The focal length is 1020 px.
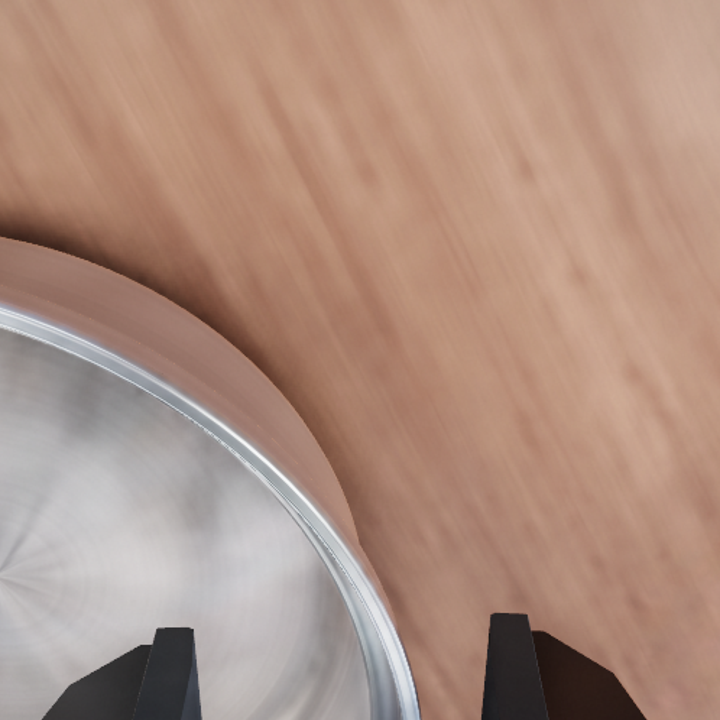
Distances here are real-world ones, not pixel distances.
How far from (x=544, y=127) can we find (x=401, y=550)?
5.2 centimetres

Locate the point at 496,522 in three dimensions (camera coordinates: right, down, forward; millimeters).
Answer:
(16, 19, 120)

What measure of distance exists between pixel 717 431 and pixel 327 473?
4.5 cm

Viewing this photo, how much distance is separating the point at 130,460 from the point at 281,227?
0.03 m

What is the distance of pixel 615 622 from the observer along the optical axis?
126 mm

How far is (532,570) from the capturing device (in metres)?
0.12

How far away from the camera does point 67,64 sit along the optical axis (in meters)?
0.10

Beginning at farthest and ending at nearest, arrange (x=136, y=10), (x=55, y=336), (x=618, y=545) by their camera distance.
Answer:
(x=618, y=545) > (x=136, y=10) > (x=55, y=336)

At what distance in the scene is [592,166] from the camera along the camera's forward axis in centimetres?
10.2

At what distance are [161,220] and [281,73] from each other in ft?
0.06

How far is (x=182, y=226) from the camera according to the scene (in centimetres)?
10.5

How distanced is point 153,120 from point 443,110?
0.03 m

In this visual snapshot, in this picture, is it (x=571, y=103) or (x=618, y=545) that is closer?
(x=571, y=103)

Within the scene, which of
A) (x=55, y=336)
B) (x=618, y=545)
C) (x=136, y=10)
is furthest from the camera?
(x=618, y=545)

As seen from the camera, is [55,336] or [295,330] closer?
[55,336]

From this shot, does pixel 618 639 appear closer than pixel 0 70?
No

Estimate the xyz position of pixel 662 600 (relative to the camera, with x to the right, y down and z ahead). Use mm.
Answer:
(37, 29, 124)

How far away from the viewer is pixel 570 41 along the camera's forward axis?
0.318 ft

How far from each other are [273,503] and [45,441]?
26mm

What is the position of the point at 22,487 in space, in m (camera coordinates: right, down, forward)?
(-0.038, 0.014, 0.115)

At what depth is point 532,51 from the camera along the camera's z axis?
9.7cm

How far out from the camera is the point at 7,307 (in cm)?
7.4

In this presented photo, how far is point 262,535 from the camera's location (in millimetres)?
118
